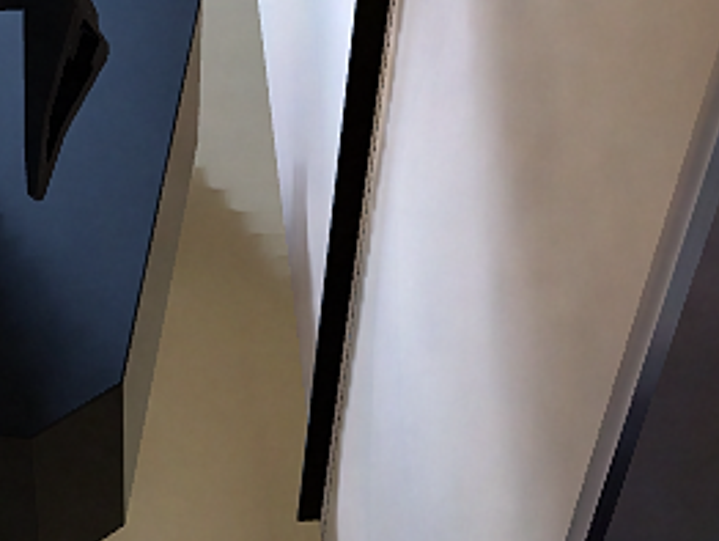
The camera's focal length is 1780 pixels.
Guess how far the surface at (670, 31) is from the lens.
roughly 59.1cm
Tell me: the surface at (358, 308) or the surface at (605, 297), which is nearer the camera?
the surface at (605, 297)
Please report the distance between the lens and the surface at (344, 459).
roughly 146.7cm
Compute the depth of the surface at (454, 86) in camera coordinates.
roughly 95.9cm
